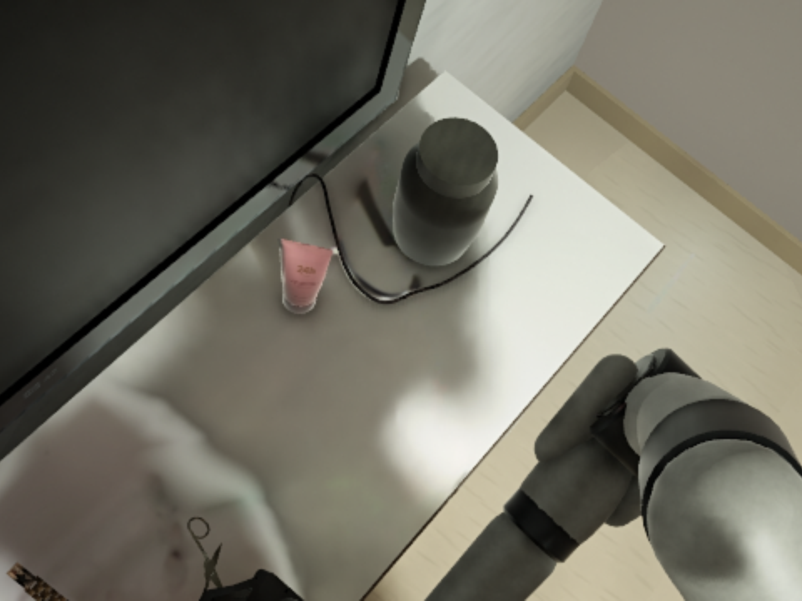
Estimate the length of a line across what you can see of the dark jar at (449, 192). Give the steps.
Physical size ≈ 10.2 cm
Opposite edges: (399, 176), (490, 206)
Size in pixels = √((490 - 399)² + (206 - 176)²) = 96 px
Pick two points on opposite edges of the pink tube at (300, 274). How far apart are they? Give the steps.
Physical size ≈ 4.6 cm
Opposite edges: (280, 270), (323, 279)
Size in pixels = √((323 - 280)² + (279 - 270)²) = 44 px
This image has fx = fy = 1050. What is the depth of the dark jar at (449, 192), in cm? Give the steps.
Distance = focal length × physical size / size in pixels = 1050 × 10.2 / 96 = 111.6 cm
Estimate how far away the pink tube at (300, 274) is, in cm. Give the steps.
Distance = focal length × physical size / size in pixels = 1050 × 4.6 / 44 = 109.8 cm
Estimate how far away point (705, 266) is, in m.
2.177
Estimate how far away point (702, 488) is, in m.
0.503
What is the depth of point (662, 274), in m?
2.147
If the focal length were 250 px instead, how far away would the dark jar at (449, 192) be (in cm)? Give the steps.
Distance = focal length × physical size / size in pixels = 250 × 10.2 / 96 = 26.6 cm
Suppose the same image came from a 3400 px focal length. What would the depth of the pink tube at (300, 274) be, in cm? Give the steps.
Distance = focal length × physical size / size in pixels = 3400 × 4.6 / 44 = 355.5 cm
